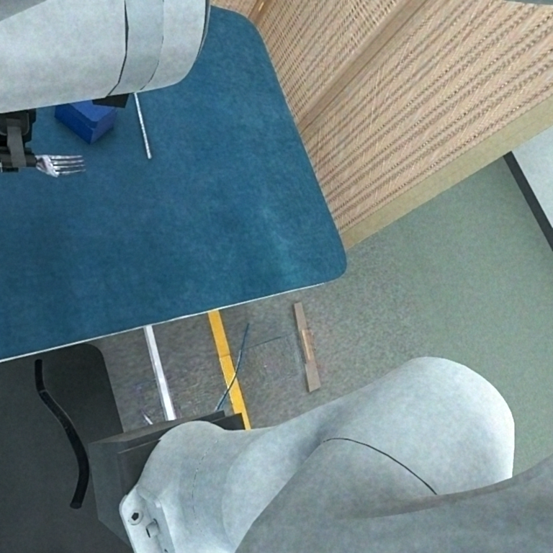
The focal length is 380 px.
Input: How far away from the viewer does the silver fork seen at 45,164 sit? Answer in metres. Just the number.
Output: 0.418
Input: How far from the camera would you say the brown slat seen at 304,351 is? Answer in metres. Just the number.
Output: 1.531
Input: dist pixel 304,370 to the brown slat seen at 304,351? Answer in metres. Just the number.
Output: 0.073
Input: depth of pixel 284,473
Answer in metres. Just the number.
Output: 0.305
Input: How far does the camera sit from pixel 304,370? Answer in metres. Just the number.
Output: 1.512
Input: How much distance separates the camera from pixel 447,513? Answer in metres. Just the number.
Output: 0.154
